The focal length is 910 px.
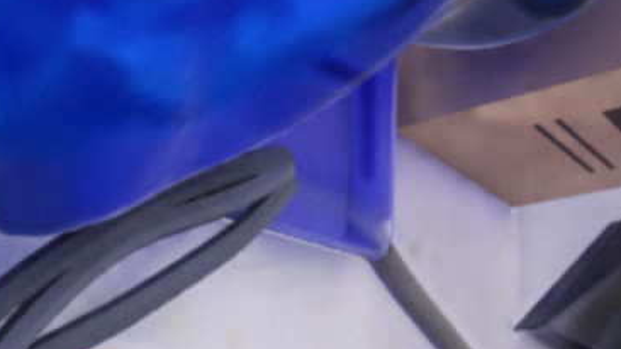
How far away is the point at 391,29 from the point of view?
15.7 cm

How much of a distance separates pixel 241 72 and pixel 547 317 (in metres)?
0.19

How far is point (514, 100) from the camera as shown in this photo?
24.0 centimetres

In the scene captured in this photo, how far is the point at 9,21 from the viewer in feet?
0.36

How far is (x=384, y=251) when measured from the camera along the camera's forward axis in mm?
220

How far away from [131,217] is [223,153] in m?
0.02

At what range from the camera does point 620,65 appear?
0.22 meters

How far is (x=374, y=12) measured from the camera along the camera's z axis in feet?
0.51

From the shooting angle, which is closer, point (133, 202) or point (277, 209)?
point (133, 202)

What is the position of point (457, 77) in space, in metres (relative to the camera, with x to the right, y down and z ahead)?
(0.040, -0.026, 0.251)

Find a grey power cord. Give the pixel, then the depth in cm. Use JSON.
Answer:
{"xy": [387, 266], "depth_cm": 23.4}

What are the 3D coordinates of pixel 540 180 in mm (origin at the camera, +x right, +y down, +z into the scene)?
(72, 2, 290)

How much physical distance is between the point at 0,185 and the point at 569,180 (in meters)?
0.21

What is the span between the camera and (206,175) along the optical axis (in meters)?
0.15

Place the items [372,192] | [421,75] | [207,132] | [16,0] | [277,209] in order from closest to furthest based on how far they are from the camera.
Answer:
[16,0] < [207,132] < [277,209] < [372,192] < [421,75]

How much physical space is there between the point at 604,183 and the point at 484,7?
0.387ft

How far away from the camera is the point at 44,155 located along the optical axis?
11.2cm

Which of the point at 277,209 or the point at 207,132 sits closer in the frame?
the point at 207,132
